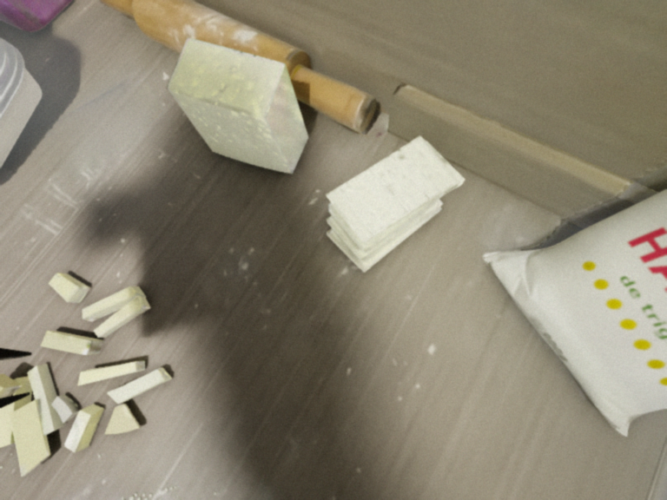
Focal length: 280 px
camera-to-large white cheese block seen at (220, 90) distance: 21.1 cm
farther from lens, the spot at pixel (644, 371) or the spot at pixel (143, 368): the spot at pixel (143, 368)
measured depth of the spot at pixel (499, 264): 23.6 cm
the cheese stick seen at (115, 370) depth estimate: 22.9 cm
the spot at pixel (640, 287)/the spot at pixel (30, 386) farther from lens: the spot at pixel (30, 386)
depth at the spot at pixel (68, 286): 25.1 cm
